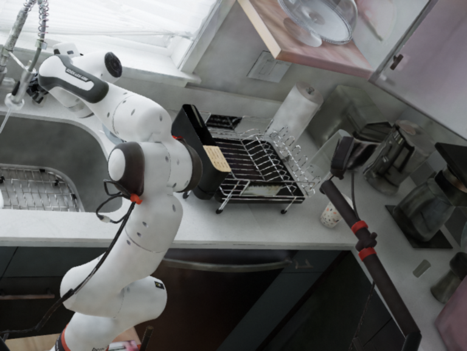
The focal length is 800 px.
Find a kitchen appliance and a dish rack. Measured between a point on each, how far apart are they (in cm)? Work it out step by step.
Kitchen appliance: at (401, 146), depth ≈ 314.7 cm
Dish rack: at (259, 180), depth ≈ 278.1 cm
Difference in the image plane ≈ 58.6 cm
Depth difference = 314.7 - 278.1 = 36.6 cm
Straight-line distance = √(difference in the image plane² + depth difference²) = √(58.6² + 36.6²) = 69.1 cm
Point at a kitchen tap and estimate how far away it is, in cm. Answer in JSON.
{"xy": [16, 102], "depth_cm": 218.9}
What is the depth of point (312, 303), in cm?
311.4
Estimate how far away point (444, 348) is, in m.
2.711
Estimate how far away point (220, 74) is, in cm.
291.4
